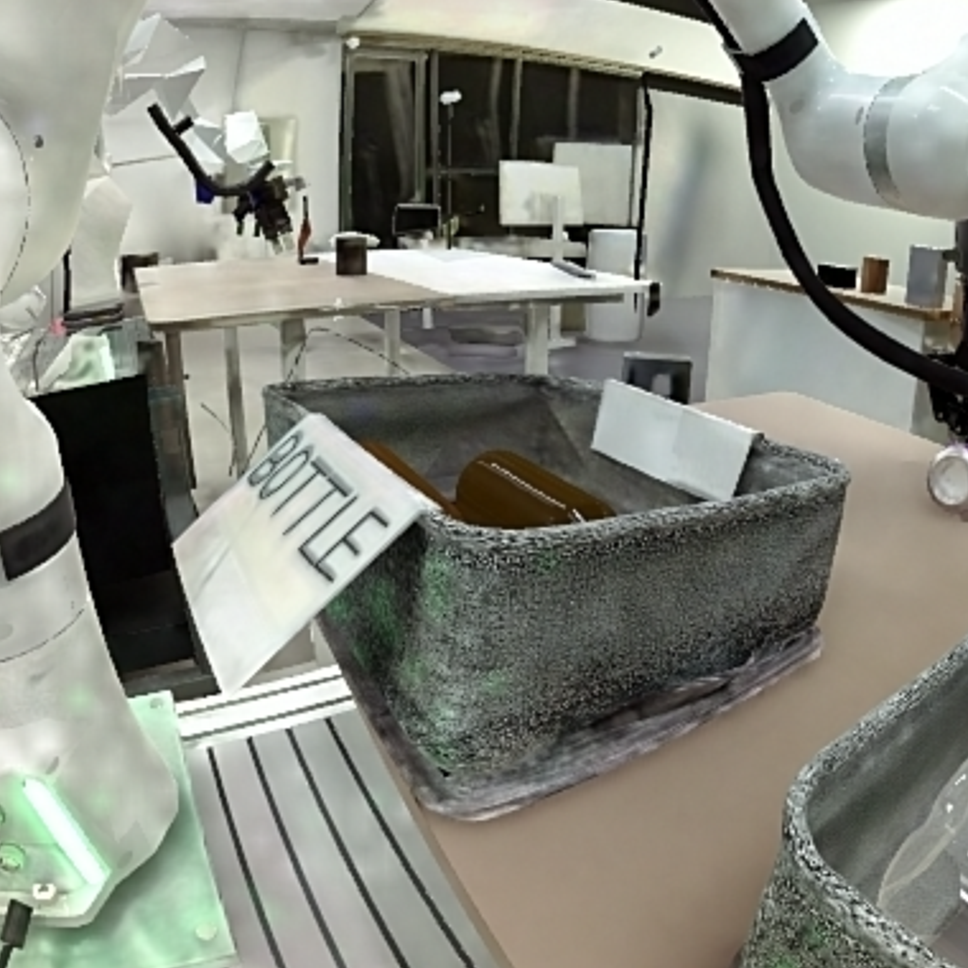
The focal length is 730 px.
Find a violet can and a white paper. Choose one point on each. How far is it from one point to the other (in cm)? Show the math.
Violet can: at (959, 469), depth ≈ 49.6 cm
White paper: at (717, 467), depth ≈ 39.9 cm
Difference across the image ≈ 21.8 cm
Depth difference = 49.6 − 39.9 = 9.7 cm
Total distance = √(difference across the image² + depth difference²) = √(21.8² + 9.7²) = 23.9 cm
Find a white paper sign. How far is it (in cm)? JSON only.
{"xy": [276, 518], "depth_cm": 26.5}
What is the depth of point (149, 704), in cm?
44.4
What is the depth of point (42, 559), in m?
0.257
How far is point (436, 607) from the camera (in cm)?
23.1
